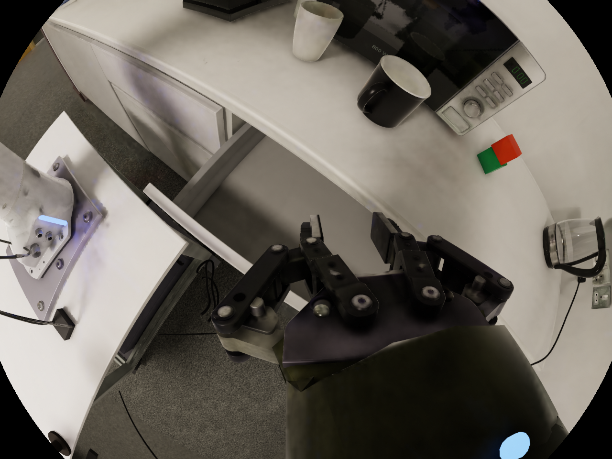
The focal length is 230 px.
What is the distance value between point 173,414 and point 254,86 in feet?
4.818

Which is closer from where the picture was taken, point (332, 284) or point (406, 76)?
point (332, 284)

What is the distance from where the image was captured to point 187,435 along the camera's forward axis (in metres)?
0.790

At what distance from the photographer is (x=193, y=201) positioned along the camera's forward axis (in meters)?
0.400

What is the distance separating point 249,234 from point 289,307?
0.768 m

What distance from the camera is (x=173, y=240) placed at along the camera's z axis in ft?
1.174

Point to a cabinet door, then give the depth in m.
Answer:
[85, 92], 0.803 m

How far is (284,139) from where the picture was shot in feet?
0.972

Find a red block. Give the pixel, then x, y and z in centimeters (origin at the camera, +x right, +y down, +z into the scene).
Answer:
[507, 148], at (41.8, -16.9, 32.6)

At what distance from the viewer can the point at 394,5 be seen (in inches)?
8.94

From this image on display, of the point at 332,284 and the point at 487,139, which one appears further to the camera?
the point at 487,139

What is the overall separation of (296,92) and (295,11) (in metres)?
0.238

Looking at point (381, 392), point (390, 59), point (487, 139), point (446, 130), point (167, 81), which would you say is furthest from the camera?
point (487, 139)

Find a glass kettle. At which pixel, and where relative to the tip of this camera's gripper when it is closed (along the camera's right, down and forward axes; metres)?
[562,242], offset (0.761, 0.044, 0.213)

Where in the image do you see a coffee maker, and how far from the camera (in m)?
(257, 5), 0.326 m

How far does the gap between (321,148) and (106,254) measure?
425 mm

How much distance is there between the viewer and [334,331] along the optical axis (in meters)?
0.068

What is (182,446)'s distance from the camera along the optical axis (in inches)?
29.80

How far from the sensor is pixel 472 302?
2.77 inches

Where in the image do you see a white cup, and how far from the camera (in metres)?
(313,27), 0.253 metres

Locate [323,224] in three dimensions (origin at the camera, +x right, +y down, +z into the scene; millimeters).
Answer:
(38, -10, 486)

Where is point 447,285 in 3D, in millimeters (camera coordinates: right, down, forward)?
(80, 31, 110)
